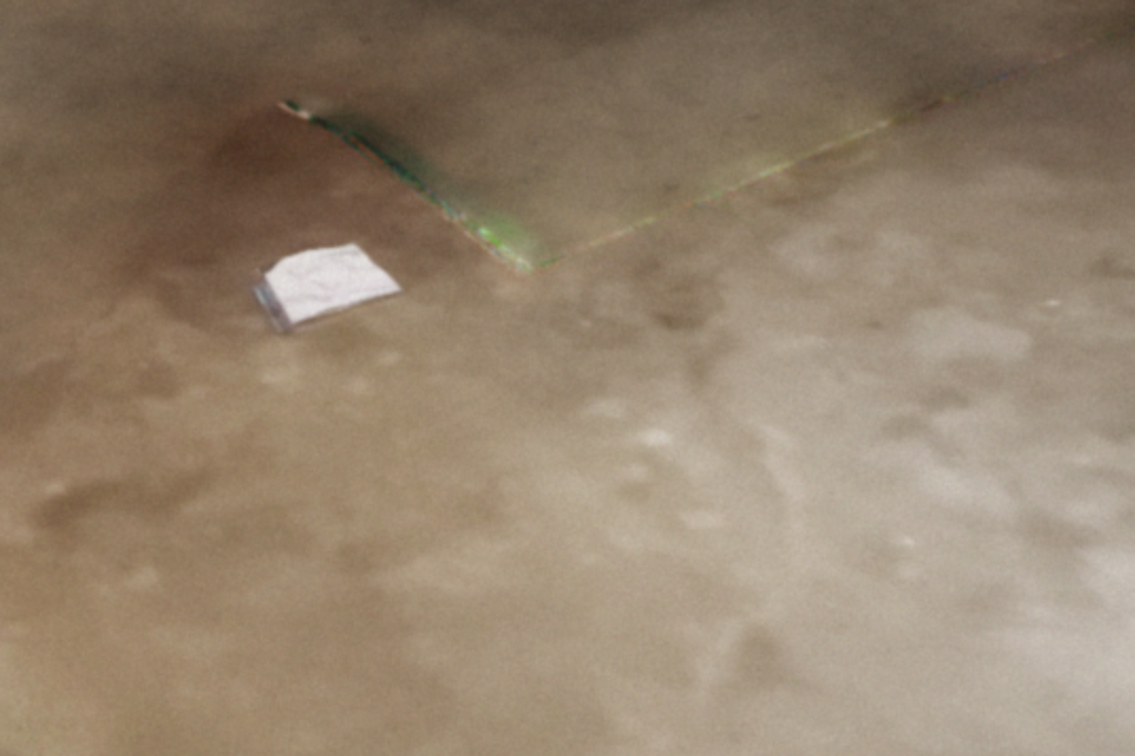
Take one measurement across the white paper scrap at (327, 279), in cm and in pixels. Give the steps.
Actual size: about 6.0 cm
Endpoints: (273, 295), (376, 265)
Apparent size = sqrt((376 - 273)^2 + (295 - 265)^2) = 107 px
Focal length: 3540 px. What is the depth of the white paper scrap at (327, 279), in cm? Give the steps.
Distance = focal length * actual size / apparent size = 3540 * 6.0 / 107 = 198.5 cm
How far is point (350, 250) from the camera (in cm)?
192.9
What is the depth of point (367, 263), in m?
1.922
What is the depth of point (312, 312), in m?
1.889
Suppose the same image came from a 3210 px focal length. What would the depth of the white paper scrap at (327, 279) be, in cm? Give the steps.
Distance = focal length * actual size / apparent size = 3210 * 6.0 / 107 = 180.0 cm
